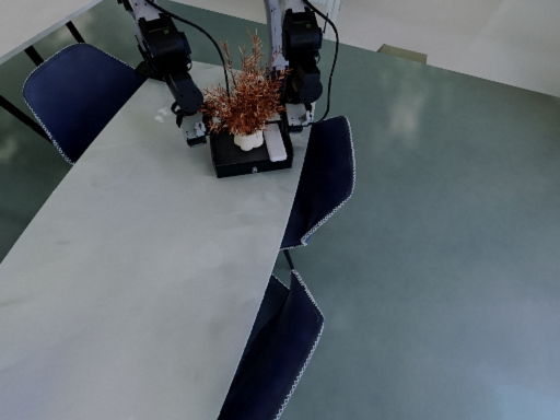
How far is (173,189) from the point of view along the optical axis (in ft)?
2.514

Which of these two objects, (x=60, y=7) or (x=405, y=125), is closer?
(x=60, y=7)

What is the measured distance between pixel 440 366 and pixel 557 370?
0.604 meters

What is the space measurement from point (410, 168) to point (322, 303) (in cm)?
112.4

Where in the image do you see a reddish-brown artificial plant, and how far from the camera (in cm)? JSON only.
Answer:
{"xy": [241, 120], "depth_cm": 60.6}

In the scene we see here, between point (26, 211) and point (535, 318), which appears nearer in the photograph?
point (535, 318)

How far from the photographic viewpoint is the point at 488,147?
1.864m

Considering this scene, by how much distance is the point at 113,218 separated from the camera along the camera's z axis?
718mm

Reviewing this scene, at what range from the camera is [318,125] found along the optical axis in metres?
0.928

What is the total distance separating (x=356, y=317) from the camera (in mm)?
1304

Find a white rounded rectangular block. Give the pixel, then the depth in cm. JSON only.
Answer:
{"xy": [276, 155], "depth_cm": 73.1}

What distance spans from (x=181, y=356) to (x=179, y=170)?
1.722 ft

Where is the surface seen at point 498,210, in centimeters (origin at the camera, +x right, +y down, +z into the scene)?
(143.3, 0.4, 163.2)

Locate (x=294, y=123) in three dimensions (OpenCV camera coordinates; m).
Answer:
(0.038, -0.225, 0.643)

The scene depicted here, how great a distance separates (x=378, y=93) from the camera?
6.733 ft

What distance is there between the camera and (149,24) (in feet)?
1.651

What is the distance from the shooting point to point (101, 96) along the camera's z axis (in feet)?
3.290

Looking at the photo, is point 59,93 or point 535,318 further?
point 535,318

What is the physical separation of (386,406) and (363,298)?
1.560 ft
